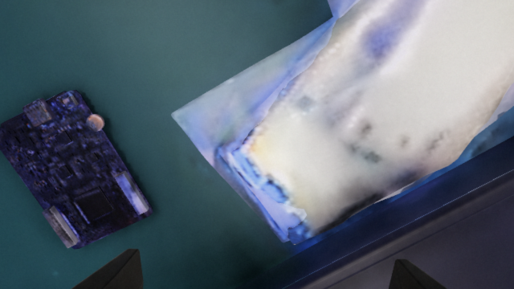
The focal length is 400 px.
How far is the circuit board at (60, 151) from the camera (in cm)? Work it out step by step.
True size ≈ 6.3 cm
Edges: (33, 101), (107, 235)
Apparent size = √((107 - 33)² + (235 - 101)²) = 153 px
Depth = focal length × true size / apparent size = 400 × 6.3 / 153 = 16.5 cm
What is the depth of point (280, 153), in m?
0.162
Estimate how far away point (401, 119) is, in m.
0.157
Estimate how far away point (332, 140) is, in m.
0.160
